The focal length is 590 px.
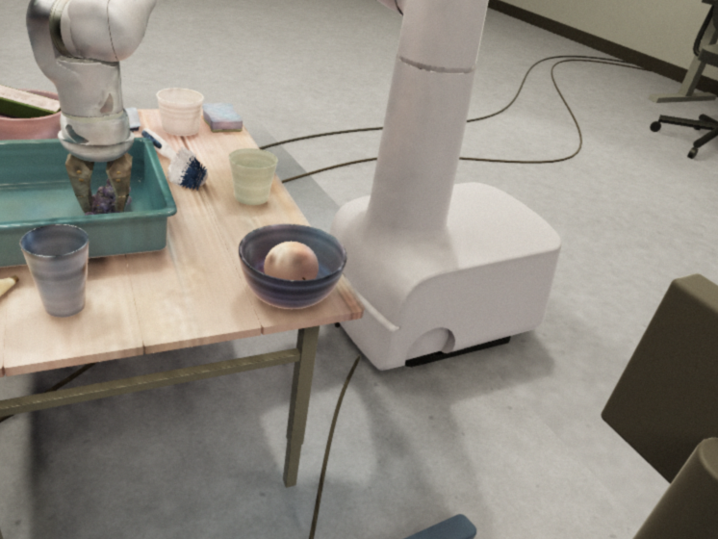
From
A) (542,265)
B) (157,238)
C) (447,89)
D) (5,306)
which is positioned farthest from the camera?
(542,265)

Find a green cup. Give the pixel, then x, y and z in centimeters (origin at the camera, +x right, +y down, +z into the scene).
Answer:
[257,187], at (-17.5, -14.2, 102.6)

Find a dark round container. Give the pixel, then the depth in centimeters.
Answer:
[272, 236], 86.3 centimeters

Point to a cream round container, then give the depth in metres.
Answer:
(189, 109), 1.219 metres

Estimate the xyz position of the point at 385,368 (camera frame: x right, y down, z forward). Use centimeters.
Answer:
(5.8, 21.7, 130.4)

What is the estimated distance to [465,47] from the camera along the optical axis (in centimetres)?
106.4

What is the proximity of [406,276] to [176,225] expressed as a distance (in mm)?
485

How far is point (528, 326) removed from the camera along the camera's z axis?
1470 millimetres

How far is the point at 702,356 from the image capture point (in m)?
0.39

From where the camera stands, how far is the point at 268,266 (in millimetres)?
806

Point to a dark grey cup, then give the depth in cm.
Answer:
[51,271], 69.2 cm

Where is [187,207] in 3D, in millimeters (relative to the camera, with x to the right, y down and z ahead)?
(-292, -106, 1013)

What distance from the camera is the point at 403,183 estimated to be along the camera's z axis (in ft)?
3.94

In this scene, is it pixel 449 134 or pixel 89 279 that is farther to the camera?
pixel 449 134

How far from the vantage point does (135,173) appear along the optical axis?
1.05 metres

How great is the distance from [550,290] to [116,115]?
1.04 metres

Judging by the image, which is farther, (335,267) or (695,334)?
(335,267)

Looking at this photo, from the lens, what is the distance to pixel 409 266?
49.11 inches

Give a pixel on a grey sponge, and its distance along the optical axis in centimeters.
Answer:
[215,112], 132.1 centimeters

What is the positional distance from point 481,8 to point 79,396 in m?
0.90

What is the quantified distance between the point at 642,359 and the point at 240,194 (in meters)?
0.76

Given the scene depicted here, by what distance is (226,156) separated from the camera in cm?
120.3
